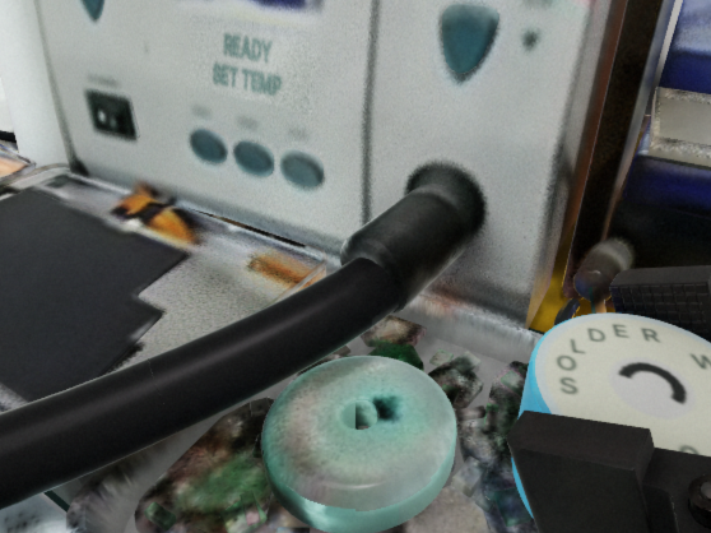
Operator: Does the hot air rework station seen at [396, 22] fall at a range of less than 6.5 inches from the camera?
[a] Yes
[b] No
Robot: a
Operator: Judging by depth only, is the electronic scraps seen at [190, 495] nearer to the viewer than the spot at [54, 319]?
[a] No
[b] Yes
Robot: b
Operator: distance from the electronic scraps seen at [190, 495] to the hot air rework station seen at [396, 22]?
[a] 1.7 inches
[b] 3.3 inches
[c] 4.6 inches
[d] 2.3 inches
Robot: c
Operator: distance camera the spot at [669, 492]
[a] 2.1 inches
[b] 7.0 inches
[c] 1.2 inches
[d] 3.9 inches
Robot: a
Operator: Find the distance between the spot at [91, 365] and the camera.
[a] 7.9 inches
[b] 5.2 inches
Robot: b
